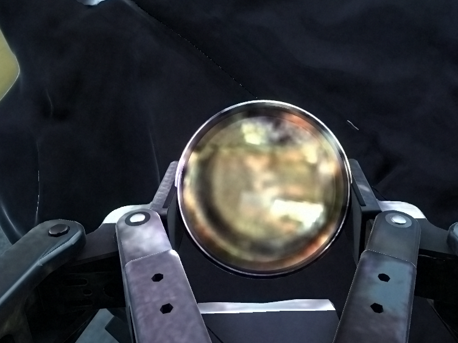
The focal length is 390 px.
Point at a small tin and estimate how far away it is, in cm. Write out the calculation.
Position in the image: (237, 171)
Edge pixels: (263, 99), (263, 279)
Size in the image = 279 − 99 = 180 px
True size ≈ 5.9 cm
Distance from the camera = focal length × true size ÷ size in the image = 390 × 5.9 ÷ 180 = 12.8 cm
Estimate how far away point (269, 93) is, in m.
0.286
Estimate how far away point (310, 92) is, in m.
0.280
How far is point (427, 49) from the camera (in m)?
0.280
